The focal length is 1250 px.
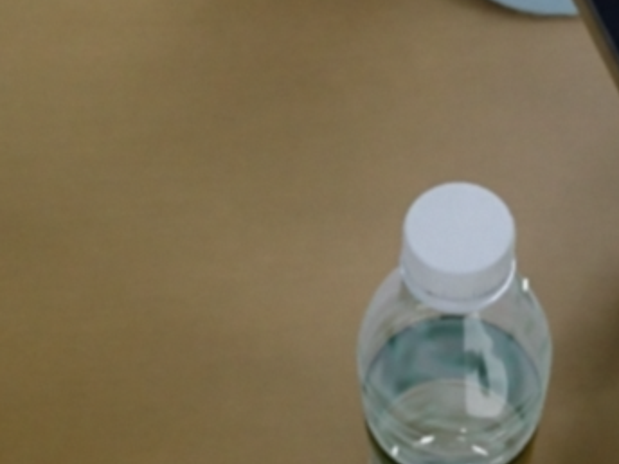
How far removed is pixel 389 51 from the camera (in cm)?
66.1

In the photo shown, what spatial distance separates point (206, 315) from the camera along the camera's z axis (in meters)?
0.588

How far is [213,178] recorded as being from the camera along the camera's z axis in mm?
628

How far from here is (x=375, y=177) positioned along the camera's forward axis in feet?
2.037

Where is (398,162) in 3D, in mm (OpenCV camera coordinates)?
(45, -35, 624)

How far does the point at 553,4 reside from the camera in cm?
66.3

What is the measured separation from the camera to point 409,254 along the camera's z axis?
0.333 m

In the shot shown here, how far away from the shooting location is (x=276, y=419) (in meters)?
0.558

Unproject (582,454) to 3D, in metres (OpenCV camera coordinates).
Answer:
(0.120, 0.098, 0.536)

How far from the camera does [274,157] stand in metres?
0.632

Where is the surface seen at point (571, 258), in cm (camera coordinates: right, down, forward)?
(12.5, 1.2, 58.8)

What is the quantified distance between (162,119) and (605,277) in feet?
0.780

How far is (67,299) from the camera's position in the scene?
599mm
